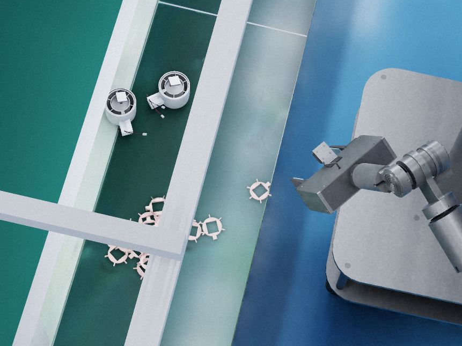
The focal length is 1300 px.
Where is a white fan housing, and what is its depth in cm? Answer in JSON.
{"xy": [170, 86], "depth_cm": 258.3}
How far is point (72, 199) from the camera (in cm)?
203.5
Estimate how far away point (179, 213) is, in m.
1.679
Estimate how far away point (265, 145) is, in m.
2.593
